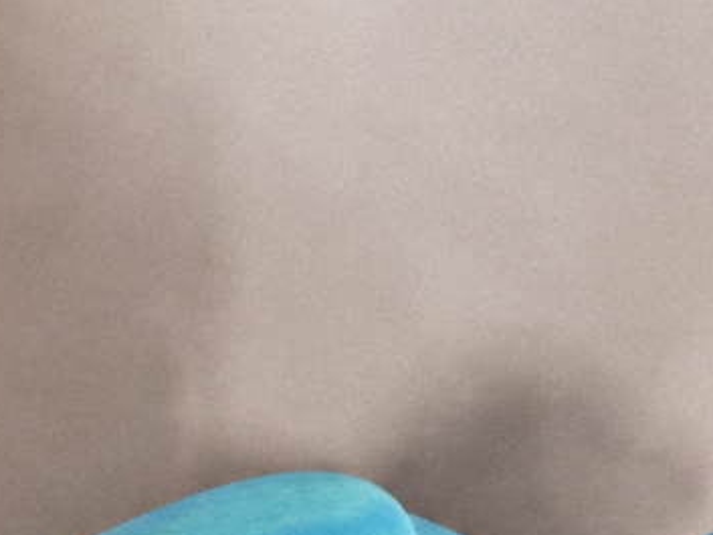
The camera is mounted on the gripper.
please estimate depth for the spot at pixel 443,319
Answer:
Approximately 257 millimeters.
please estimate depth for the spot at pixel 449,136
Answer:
Approximately 246 millimeters.
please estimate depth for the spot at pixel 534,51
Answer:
Approximately 244 millimeters.
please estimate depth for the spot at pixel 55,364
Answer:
Approximately 246 millimeters.
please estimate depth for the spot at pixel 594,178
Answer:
Approximately 254 millimeters.
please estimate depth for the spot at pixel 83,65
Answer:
Approximately 230 millimeters.
